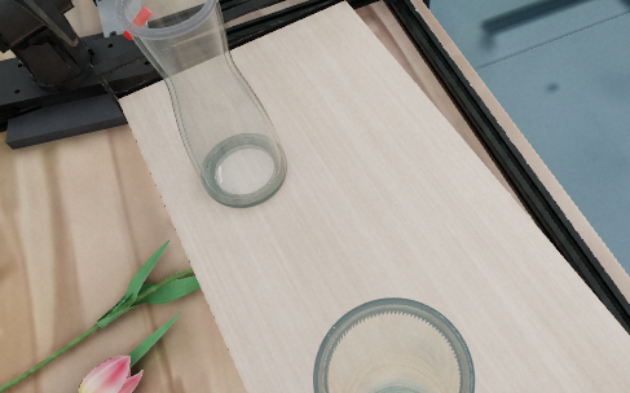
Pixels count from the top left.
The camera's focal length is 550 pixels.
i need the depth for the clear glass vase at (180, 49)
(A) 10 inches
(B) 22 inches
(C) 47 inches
A
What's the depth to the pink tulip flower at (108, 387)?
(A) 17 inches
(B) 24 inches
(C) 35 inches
A
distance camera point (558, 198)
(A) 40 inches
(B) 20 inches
B
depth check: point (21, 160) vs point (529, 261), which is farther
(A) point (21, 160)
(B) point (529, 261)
A
